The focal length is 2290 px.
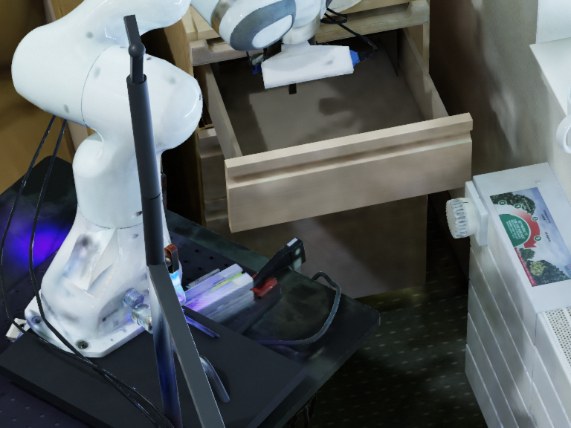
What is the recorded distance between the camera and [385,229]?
391.9cm

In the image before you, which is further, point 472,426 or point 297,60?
point 472,426

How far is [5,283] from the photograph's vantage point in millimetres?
3152

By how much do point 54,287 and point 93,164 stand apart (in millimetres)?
191

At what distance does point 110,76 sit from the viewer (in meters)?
2.768

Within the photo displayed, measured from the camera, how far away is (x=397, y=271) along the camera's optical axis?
3.996 m

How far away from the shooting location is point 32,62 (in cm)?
281.1

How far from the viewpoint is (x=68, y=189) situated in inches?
129.54

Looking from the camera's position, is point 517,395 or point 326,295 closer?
point 326,295

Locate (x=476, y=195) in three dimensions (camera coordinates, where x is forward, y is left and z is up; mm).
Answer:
(3445, -287, 27)

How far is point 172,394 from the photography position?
9.060ft

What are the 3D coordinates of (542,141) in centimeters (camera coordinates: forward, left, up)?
(350.0, -39.2, 11.1)

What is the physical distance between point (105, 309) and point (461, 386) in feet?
3.812

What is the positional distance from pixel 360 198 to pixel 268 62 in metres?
0.286

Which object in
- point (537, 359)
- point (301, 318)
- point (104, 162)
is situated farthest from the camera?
point (537, 359)

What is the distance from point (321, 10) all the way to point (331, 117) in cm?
30.6

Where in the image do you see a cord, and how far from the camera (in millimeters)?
(327, 277), 3131 millimeters

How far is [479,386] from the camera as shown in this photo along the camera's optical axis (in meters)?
3.678
